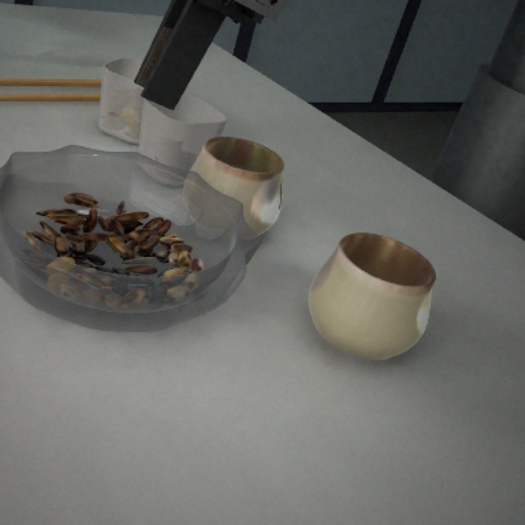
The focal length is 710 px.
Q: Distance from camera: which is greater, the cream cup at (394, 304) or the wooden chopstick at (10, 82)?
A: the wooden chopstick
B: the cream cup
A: A: the wooden chopstick
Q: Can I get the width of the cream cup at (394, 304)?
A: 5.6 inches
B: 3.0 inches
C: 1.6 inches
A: B: 3.0 inches
